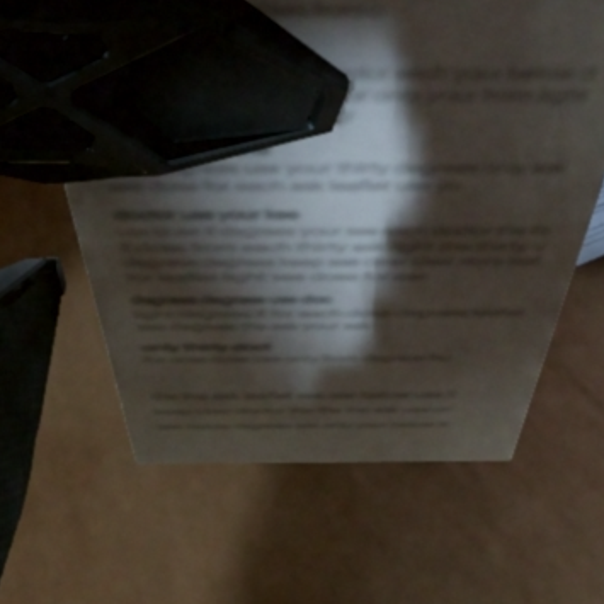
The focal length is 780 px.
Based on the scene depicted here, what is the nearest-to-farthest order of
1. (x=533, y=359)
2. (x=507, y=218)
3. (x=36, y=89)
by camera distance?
(x=36, y=89)
(x=507, y=218)
(x=533, y=359)

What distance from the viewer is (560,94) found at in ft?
0.26

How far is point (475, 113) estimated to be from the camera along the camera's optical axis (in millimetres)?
81

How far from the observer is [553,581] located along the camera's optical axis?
0.719ft

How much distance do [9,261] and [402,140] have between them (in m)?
0.25

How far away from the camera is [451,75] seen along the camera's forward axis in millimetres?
77

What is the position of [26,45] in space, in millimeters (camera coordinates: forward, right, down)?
(65, -24, -22)

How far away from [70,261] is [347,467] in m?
0.14

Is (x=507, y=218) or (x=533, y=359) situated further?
(x=533, y=359)

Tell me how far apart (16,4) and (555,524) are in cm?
21.3

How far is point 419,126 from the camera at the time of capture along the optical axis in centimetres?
8.2

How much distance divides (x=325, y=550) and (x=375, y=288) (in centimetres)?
14.3

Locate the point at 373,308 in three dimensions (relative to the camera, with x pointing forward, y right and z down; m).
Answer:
(0.104, 0.009, 0.001)

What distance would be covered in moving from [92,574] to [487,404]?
0.475ft

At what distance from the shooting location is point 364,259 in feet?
0.32

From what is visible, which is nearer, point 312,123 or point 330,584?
point 312,123

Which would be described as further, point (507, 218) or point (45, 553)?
point (45, 553)

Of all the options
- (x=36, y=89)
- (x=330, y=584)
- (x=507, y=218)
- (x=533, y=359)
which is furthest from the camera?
(x=330, y=584)

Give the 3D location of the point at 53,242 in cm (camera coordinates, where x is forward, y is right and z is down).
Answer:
(31.0, -9.9, -2.4)

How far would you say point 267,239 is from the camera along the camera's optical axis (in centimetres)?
9.4

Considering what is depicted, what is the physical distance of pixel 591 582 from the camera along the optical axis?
0.22 meters

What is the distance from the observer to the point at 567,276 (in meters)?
0.10
